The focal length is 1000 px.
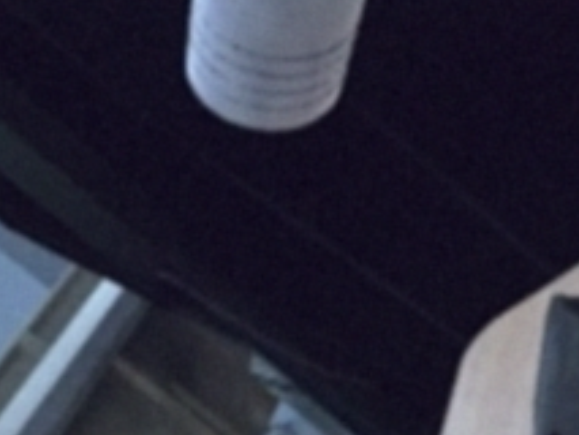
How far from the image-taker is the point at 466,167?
144.3 centimetres

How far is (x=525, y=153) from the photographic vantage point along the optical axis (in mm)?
1433

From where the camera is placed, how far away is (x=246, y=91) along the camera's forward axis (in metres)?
0.15

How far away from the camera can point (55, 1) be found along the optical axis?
1.45 m

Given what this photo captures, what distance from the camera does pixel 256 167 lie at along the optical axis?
153.4 cm

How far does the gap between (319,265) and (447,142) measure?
0.35 meters

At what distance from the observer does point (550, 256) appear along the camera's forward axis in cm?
148.1

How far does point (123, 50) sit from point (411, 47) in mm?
419

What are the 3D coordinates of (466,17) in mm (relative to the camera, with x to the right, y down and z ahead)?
(241, -273, 1378)

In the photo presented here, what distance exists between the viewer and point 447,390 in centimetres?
187.0

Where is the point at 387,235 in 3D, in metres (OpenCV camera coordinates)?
(0.152, 0.028, 1.561)

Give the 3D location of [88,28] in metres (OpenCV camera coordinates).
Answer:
(-0.295, -0.276, 1.463)

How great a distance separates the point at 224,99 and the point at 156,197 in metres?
1.47

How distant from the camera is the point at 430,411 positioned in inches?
77.09

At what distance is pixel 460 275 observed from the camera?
1.57 metres

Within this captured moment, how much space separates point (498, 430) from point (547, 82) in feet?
3.25
